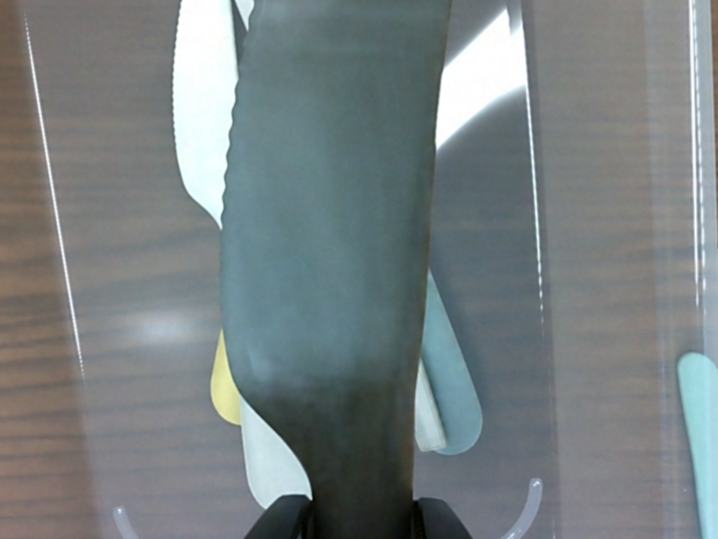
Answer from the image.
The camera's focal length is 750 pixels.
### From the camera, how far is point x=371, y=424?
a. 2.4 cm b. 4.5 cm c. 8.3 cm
c.

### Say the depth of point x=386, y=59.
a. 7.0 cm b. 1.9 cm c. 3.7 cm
a.

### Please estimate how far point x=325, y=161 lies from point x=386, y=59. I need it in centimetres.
1.1 cm

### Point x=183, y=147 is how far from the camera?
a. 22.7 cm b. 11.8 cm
a.

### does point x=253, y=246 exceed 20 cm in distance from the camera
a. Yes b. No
b.

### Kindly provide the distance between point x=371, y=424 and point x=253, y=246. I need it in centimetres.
2.4 cm

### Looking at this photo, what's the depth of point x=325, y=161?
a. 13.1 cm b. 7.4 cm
b.

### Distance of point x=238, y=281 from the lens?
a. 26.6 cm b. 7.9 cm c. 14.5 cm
b.

